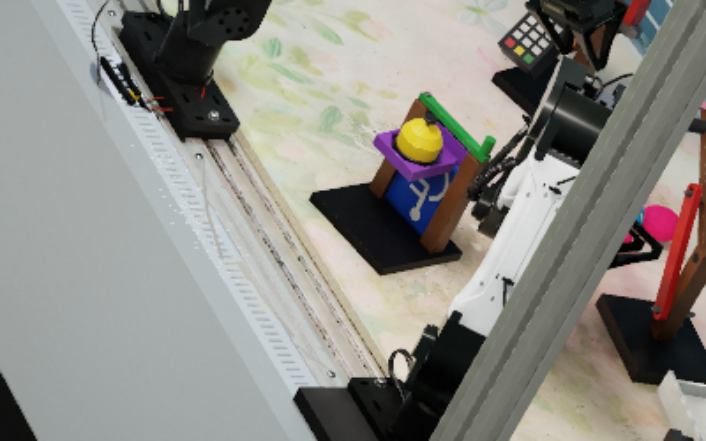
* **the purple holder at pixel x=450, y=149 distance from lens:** 4.4 meters.
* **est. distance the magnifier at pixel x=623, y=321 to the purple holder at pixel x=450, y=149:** 0.3 meters.
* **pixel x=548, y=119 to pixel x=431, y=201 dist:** 0.4 meters.
